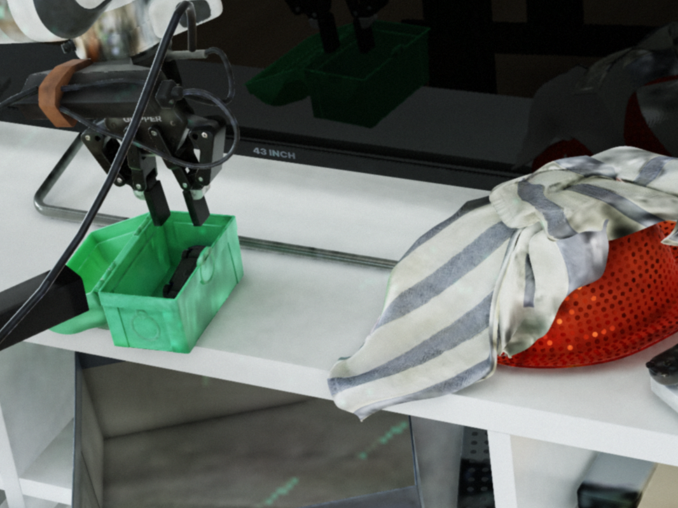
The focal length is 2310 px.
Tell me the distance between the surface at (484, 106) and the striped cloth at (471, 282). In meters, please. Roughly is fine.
0.2 m
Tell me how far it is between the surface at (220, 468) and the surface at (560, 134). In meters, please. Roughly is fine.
0.5 m
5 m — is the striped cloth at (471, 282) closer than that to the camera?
yes
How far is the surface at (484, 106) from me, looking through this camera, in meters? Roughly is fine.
2.1 m
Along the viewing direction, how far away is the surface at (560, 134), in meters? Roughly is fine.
2.1 m
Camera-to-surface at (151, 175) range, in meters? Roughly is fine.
2.1 m
